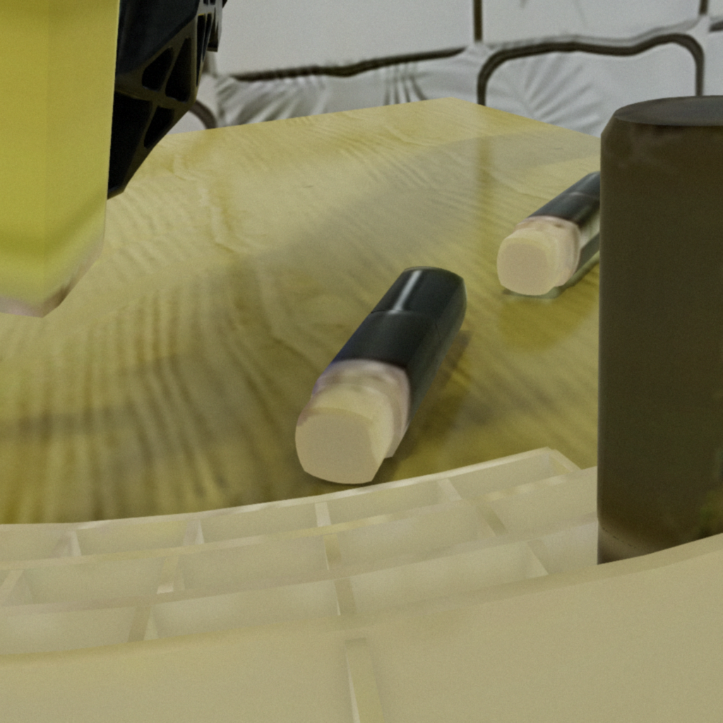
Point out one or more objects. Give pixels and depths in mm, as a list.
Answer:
- black lipstick (380, 380): 197 mm

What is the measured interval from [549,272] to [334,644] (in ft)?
0.691

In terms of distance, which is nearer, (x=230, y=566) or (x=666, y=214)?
(x=666, y=214)

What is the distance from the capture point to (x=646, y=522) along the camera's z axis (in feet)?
0.334

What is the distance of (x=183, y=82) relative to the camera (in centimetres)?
14.7

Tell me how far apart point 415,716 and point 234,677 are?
19 millimetres

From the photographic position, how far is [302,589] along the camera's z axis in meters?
0.121

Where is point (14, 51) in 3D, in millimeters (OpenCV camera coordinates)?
(-27, -24, 73)

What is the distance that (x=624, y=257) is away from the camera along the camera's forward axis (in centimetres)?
9.3

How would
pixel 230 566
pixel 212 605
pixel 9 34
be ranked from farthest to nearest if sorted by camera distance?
1. pixel 230 566
2. pixel 212 605
3. pixel 9 34

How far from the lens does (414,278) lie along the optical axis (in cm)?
25.1

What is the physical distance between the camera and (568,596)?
90 mm

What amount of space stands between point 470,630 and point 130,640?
4.7 centimetres

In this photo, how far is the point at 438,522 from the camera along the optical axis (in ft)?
0.470

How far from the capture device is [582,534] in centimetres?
12.6

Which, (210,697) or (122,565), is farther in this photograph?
(122,565)

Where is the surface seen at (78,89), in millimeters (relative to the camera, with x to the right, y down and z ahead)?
(-24, -23, 81)

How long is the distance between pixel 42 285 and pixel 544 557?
0.072 metres
